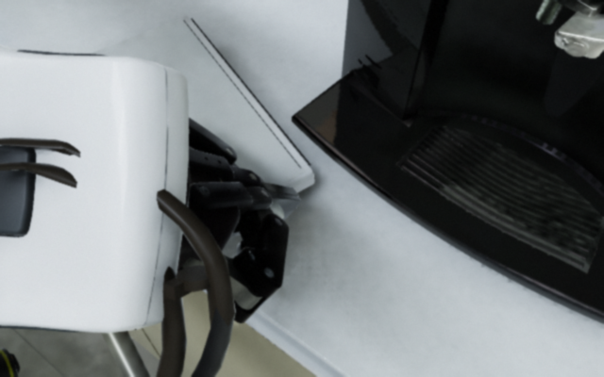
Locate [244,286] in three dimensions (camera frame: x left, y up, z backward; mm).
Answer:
(24, -41, -237)

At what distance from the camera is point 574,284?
0.308 meters

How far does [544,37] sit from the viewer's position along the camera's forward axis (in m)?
0.310

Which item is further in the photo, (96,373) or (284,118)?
(96,373)

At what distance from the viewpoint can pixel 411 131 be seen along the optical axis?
366 mm

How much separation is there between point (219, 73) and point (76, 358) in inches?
37.93

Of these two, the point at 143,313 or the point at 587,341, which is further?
the point at 587,341

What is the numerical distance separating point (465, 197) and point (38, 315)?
0.877 ft

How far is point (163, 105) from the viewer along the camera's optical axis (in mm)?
128

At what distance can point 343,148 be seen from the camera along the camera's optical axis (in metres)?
0.357

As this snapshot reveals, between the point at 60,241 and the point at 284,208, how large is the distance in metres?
0.205

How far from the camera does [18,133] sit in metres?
0.128

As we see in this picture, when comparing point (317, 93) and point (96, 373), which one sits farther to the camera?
point (96, 373)

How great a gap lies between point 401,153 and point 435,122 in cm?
3.5

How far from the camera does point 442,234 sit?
325 millimetres

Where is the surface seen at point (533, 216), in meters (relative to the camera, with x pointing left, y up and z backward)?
(-0.136, -0.016, -0.332)

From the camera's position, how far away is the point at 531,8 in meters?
0.300

